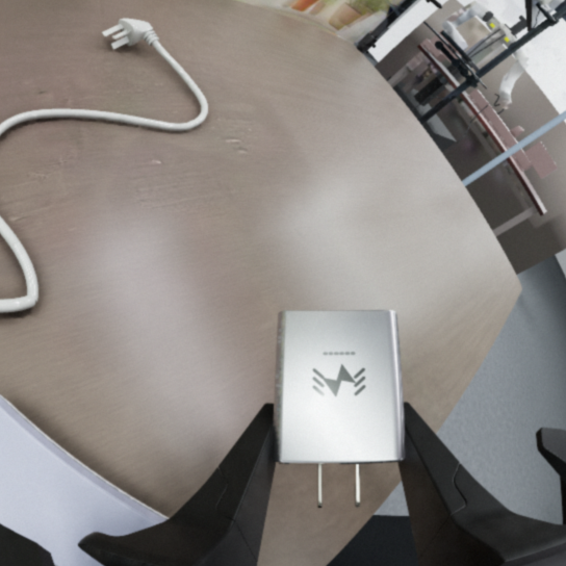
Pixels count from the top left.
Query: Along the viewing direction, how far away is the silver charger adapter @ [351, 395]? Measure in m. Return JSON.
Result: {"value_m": 0.104}
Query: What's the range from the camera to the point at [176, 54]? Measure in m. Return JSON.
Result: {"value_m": 0.318}
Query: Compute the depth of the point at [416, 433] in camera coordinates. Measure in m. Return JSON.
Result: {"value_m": 0.094}
